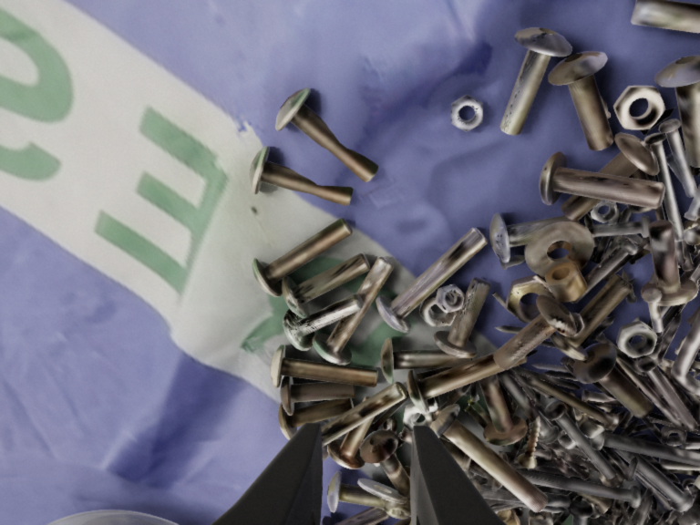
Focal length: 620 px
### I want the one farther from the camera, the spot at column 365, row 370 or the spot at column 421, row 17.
The spot at column 365, row 370 is farther.

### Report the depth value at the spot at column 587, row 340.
That's 16 centimeters.

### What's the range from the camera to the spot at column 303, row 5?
Close to 14 centimeters.

